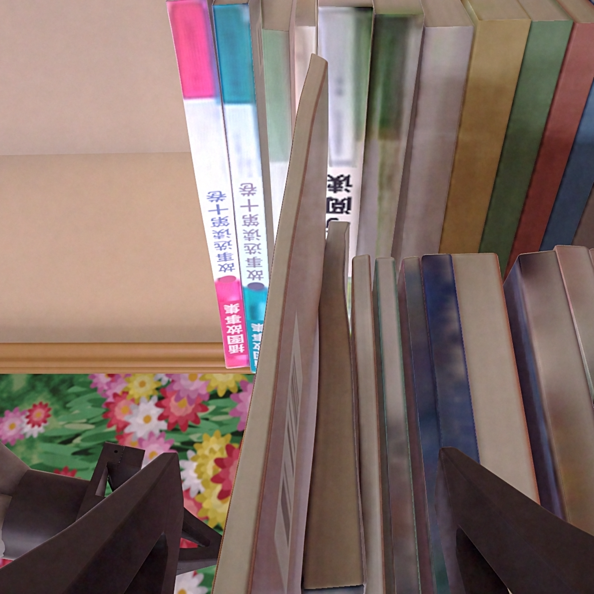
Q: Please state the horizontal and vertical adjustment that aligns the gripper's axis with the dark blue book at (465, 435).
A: right 48 millimeters, then down 30 millimeters
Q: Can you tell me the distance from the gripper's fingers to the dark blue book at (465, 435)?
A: 76 millimeters
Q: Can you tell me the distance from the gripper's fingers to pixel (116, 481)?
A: 323 millimeters
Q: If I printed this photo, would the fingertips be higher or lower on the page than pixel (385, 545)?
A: higher
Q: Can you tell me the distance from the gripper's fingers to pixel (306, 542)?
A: 31 millimeters
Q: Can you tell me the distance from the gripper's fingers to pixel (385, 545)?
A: 87 millimeters
